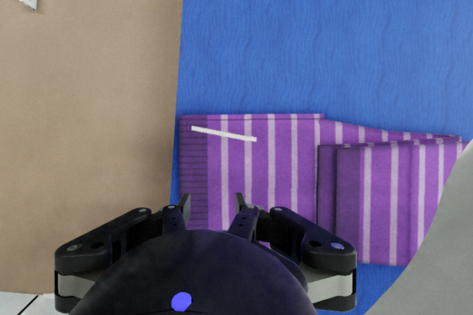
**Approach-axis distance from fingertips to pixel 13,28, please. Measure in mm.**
145 millimeters

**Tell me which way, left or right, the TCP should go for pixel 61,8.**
Left

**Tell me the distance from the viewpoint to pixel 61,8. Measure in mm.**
336 millimeters

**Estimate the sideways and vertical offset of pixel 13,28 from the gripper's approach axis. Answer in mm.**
330 millimeters to the left, 237 millimeters up

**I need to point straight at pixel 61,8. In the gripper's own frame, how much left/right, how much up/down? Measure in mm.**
252 millimeters to the left, 270 millimeters up

